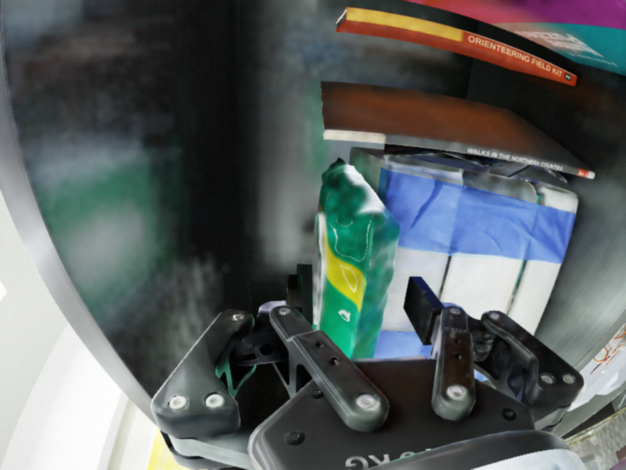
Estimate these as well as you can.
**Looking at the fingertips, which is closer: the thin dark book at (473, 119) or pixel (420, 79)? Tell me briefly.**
My pick is the thin dark book at (473, 119).

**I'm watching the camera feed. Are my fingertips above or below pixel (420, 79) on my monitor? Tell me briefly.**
In the 2D image, the fingertips are below pixel (420, 79).

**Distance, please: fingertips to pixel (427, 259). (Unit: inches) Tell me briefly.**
Approximately 2.9 inches.

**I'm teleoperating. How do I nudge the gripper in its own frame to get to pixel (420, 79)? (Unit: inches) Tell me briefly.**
Shift 5.3 inches right, 7.3 inches up and 10.5 inches forward.

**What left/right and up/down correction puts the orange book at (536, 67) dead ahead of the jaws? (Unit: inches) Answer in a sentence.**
Move 6.3 inches right and 6.3 inches up to align with the orange book at (536, 67).

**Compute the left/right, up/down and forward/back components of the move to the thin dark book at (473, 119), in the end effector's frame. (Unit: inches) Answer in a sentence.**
Move the gripper 4.4 inches right, 4.3 inches up and 3.1 inches forward.

